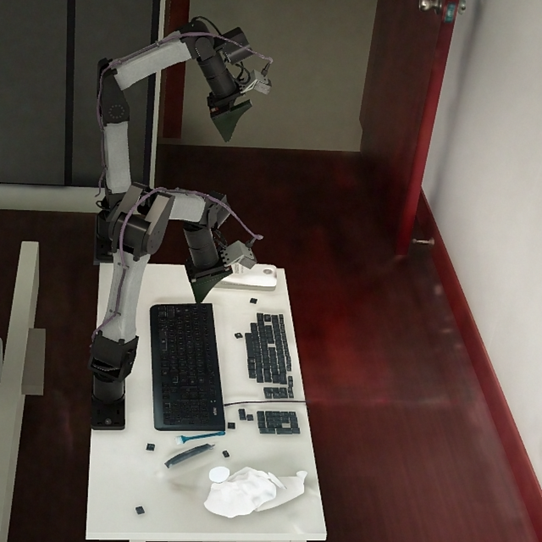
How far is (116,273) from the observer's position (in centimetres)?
242.7

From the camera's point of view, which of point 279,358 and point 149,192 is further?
point 279,358

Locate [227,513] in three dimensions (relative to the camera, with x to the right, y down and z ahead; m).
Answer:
(-0.082, 0.457, 2.295)

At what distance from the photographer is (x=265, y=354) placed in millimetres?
2730

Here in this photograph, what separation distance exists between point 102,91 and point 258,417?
844 mm

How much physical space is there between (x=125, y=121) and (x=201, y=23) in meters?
0.289

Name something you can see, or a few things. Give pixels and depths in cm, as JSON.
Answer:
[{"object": "white crumpled bag", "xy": [239, 501], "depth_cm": 230.8}, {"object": "black keyboard", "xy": [182, 395], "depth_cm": 257.6}]

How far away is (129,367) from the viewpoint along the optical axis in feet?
8.194

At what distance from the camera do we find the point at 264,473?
7.729 ft

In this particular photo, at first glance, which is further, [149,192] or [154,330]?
[154,330]

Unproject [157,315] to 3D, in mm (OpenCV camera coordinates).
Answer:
(-262, 102, 2804)

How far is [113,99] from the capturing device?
2.798 meters

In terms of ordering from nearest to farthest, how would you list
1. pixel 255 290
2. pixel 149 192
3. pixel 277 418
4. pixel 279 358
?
pixel 149 192 → pixel 277 418 → pixel 279 358 → pixel 255 290

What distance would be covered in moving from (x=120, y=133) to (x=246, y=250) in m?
0.432

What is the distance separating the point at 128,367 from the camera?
249.5 centimetres

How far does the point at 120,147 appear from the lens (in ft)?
9.513

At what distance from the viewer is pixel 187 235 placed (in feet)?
8.746

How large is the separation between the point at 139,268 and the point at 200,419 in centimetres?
34.5
